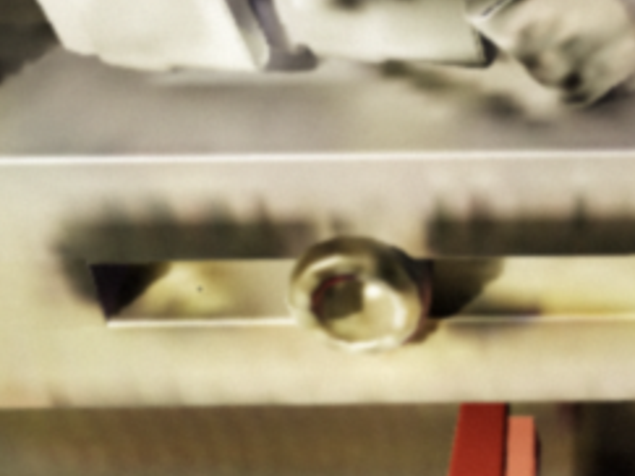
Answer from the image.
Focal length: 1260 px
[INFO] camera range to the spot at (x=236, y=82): 4 inches.
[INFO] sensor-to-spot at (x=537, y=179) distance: 3 inches.
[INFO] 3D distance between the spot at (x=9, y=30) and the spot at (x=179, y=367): 1 inch.
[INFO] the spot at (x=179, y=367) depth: 4 inches.
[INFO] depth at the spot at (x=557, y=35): 3 inches.
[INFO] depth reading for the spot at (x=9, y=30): 4 inches.
